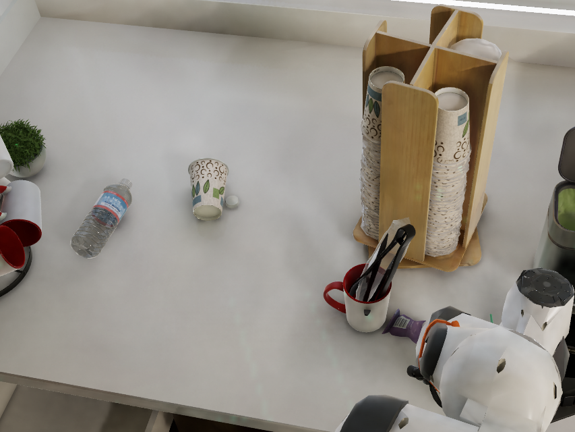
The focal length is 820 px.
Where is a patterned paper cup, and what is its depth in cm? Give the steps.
Position in the image: (207, 183)
Edges: (208, 157), (208, 220)
Size in the image = 220 - 157 = 63 px
Real size ≈ 13.3 cm
Depth = focal length * real size / size in the image = 820 * 13.3 / 63 = 173.1 cm
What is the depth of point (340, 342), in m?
1.537
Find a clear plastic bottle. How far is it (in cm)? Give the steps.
Position in the image: (96, 235)
Edges: (79, 255), (129, 180)
Size in the image = sqrt((129 - 79)^2 + (255 - 180)^2) = 90 px
Real size ≈ 19.7 cm
Depth = focal length * real size / size in the image = 820 * 19.7 / 90 = 179.5 cm
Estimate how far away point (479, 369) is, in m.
0.698
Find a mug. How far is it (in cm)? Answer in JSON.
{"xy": [7, 250], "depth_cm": 156.7}
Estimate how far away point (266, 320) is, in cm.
157.6
